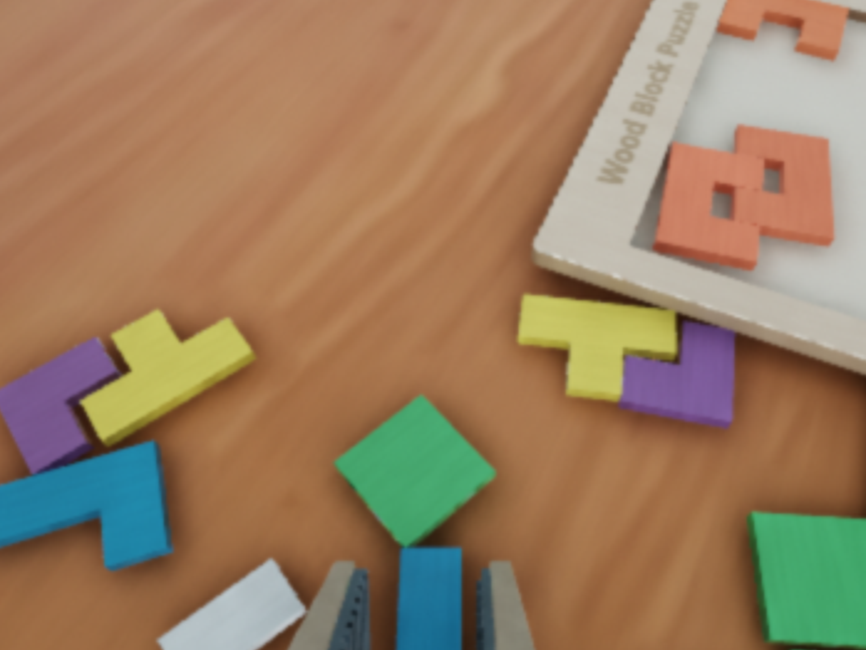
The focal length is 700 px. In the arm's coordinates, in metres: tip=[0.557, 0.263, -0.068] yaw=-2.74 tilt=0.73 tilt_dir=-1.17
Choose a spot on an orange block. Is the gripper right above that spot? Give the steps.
Orange block: pixel (683, 207)
Where the gripper would land: (426, 625)
Offset right in the image ≈ 0.076 m
Offset up in the image ≈ 0.120 m
Image right, in the arm's axes = (cos(yaw), sin(yaw)) = (cos(-2.74), sin(-2.74)) = (-0.920, -0.391)
Image up, in the arm's axes = (-sin(yaw), cos(yaw)) = (0.391, -0.920)
Move = offset right * image right + offset up * image up = 0.076 * (-0.920, -0.391) + 0.120 * (0.391, -0.920) = (-0.023, -0.140) m
Goal = tip + move = (0.557, 0.263) + (-0.023, -0.140) = (0.534, 0.123) m
Distance to move = sqrt((-0.023)^2 + (-0.140)^2) = 0.142 m
Lined up (within 0.02 m)? 0.142 >= 0.02, so no
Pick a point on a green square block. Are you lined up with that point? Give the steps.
Green square block: pixel (435, 470)
Where the gripper would land: (426, 625)
Offset right in the image ≈ 0.001 m
Offset up in the image ≈ 0.038 m
Image right, in the arm's axes = (cos(yaw), sin(yaw)) = (cos(-2.74), sin(-2.74)) = (-0.920, -0.391)
Image up, in the arm's axes = (-sin(yaw), cos(yaw)) = (0.391, -0.920)
Move = offset right * image right + offset up * image up = 0.001 * (-0.920, -0.391) + 0.038 * (0.391, -0.920) = (0.014, -0.035) m
Goal = tip + move = (0.557, 0.263) + (0.014, -0.035) = (0.571, 0.228) m
Distance to move = sqrt(0.014^2 + (-0.035)^2) = 0.038 m
Lined up (within 0.02 m)? 0.038 >= 0.02, so no
